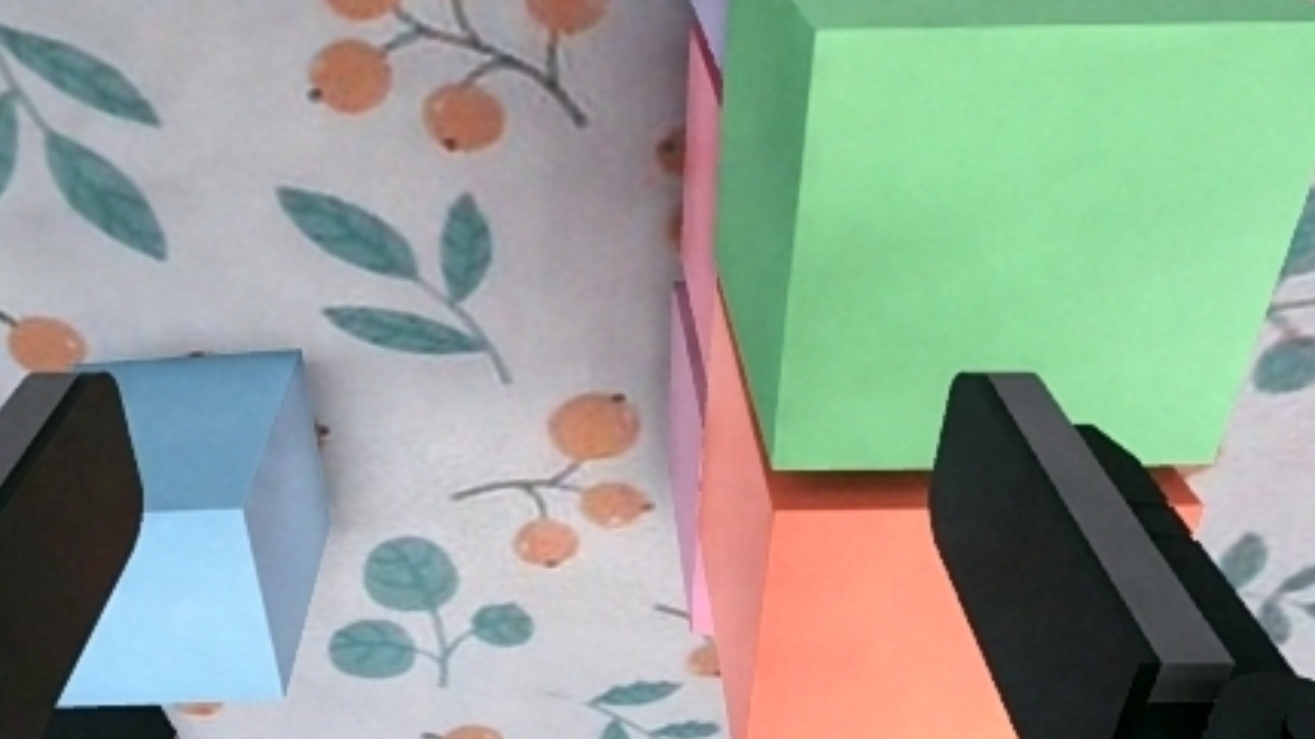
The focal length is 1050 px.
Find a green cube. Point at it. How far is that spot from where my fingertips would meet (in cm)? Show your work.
Where the fingertips would meet: at (536, 405), depth ≈ 11.5 cm
Green cube: at (935, 178), depth ≈ 14.1 cm
Forward = object depth - fingertip depth = 14.1 - 11.5 = 2.6 cm
Right of the fingertips ≈ 5.3 cm
Down from the fingertips ≈ -2.6 cm
Total distance = √(forward² + right² + down²) = √(2.6² + 5.3² + (-2.6)²) = 6.5 cm
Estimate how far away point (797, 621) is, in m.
0.178
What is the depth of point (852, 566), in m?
0.172
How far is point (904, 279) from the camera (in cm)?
14.8
